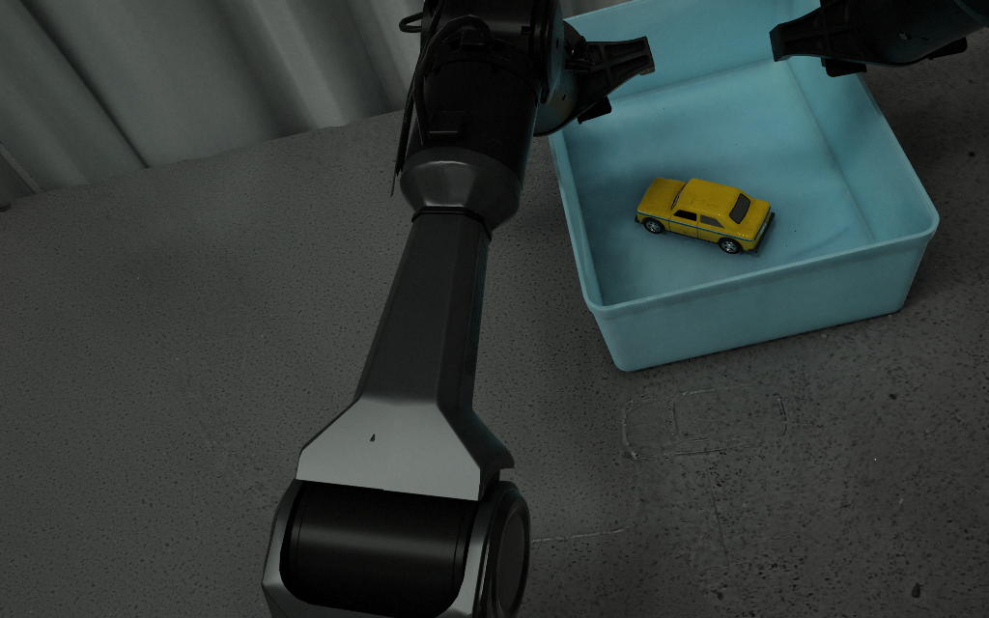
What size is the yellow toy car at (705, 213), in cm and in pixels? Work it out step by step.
Physical size ~ 10.3 cm
Edge pixels: (643, 196), (767, 230)
Size in pixels = sqrt((767 - 643)**2 + (230 - 196)**2) = 129 px
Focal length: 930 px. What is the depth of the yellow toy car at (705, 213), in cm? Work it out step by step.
Distance from the camera = focal length * physical size / size in pixels = 930 * 10.3 / 129 = 74.3 cm
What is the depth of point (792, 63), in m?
0.84
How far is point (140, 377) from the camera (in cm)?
82.8
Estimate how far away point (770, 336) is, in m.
0.69
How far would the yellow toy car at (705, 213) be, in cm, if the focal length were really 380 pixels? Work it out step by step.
Distance from the camera = focal length * physical size / size in pixels = 380 * 10.3 / 129 = 30.3 cm
